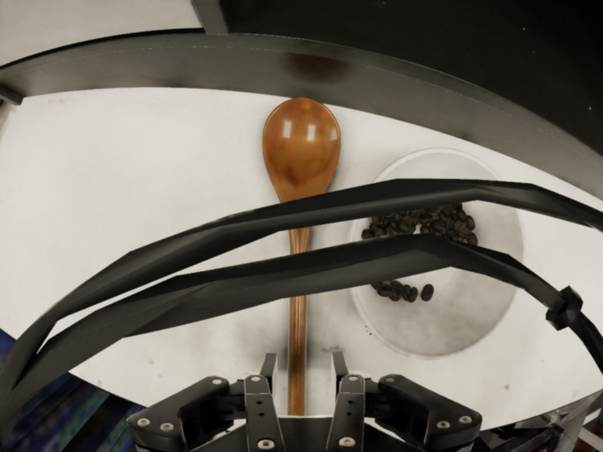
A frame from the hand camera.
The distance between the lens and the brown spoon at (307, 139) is 17.7 cm.
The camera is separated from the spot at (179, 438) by 7.3 cm.
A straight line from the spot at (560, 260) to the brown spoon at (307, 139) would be 25.7 cm long.
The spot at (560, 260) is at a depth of 18.5 cm.
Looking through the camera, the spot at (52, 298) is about 17.6 cm away.
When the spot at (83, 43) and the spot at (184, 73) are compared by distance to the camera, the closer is the spot at (83, 43).
